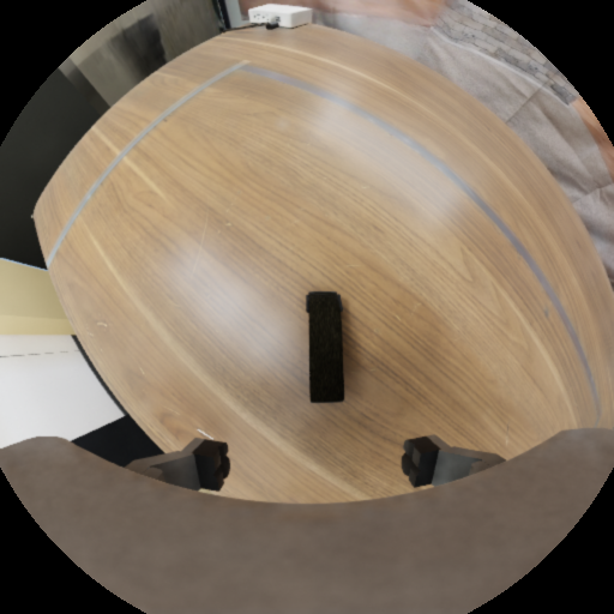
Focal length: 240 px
> Any idea how far the spot at pixel <492, 148> is from the spot at pixel <76, 200>? Report lengths in cm. Just the number.
66.1
> Could you estimate how far the spot at pixel <76, 200> is from the camera? Report lengths in cm. Just the number.
22.5
> Report the depth value at the spot at pixel <308, 548>. Report lengths in cm. Just the number.
2.7
> Which is closer: the spot at pixel <513, 278>, the spot at pixel <339, 341>?
spot at pixel <339, 341>
> What depth would a depth sensor at the camera report for the spot at pixel <492, 148>? Report lengths in cm. Just the number.
23.1
> How far does the camera sit from the spot at pixel <421, 344>? Report lengths in cm. Just the number.
20.9
